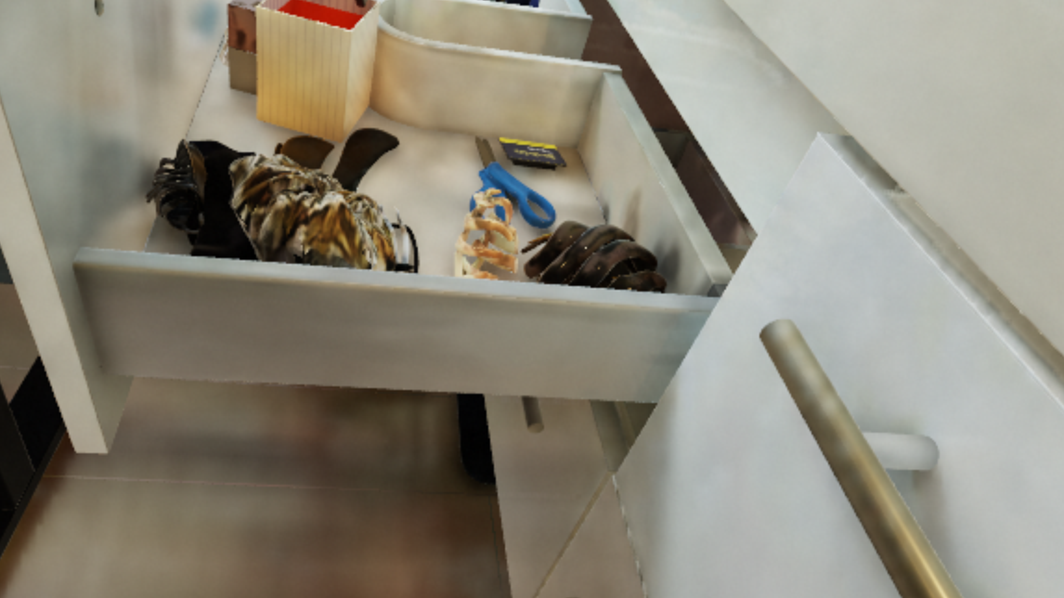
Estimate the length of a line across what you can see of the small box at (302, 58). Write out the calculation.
Physical span ≈ 9.5 cm
Opposite edges: (256, 53), (372, 66)
Apparent span = √((372 − 256)² + (66 − 53)²) = 117 px
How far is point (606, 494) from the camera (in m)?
0.430
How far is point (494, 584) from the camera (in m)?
0.982
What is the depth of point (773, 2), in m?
0.296
